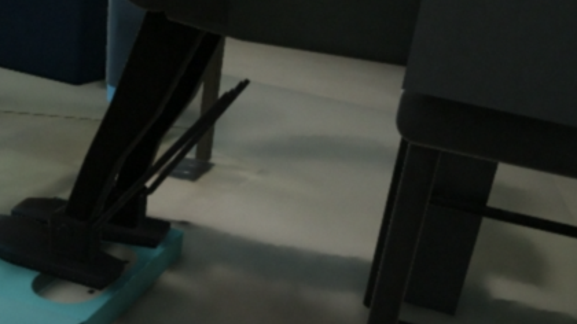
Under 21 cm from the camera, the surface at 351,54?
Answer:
No.
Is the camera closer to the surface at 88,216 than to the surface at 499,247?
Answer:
Yes.
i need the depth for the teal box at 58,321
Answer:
73.1 cm.
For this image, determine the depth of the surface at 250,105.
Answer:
212.8 cm.
